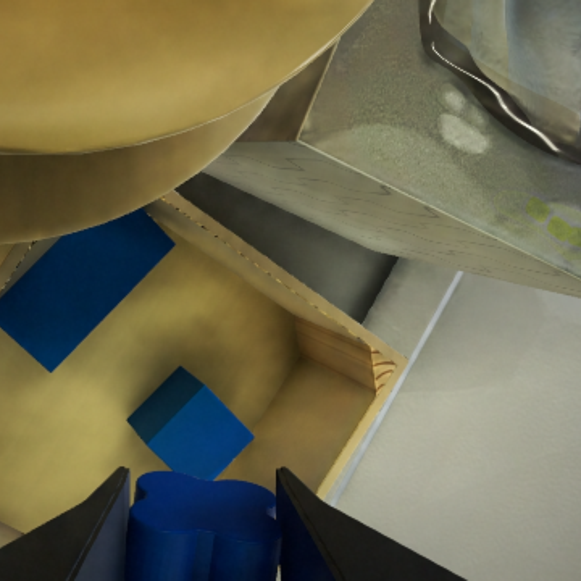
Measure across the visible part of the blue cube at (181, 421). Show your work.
Real size ≈ 3.8 cm
Edge pixels: (153, 393), (226, 466)
Apparent size = sqrt((226 - 153)^2 + (466 - 393)^2) = 103 px
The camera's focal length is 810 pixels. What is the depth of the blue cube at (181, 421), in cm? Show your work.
Distance from the camera = focal length * real size / apparent size = 810 * 3.8 / 103 = 29.9 cm
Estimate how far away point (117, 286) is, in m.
0.27
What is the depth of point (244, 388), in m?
0.32
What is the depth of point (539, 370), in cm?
30.9
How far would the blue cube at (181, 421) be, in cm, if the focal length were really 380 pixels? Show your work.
Distance from the camera = focal length * real size / apparent size = 380 * 3.8 / 103 = 14.0 cm
